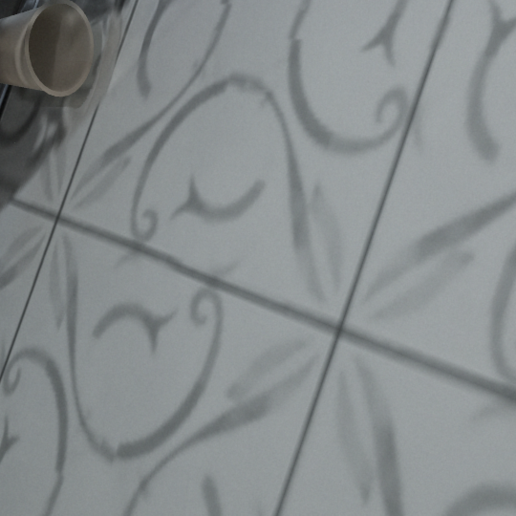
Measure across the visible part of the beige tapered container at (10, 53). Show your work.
Actual size: about 10.2 cm
Opposite edges: (18, 13), (46, 92)
Apparent size = sqrt((46 - 18)^2 + (92 - 13)^2) = 84 px
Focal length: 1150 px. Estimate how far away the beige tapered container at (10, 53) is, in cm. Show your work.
Distance = focal length * actual size / apparent size = 1150 * 10.2 / 84 = 139.6 cm
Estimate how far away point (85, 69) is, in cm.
139.6
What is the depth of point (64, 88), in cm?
137.9
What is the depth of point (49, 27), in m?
1.409
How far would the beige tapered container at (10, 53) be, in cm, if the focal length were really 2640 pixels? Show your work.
Distance = focal length * actual size / apparent size = 2640 * 10.2 / 84 = 320.6 cm
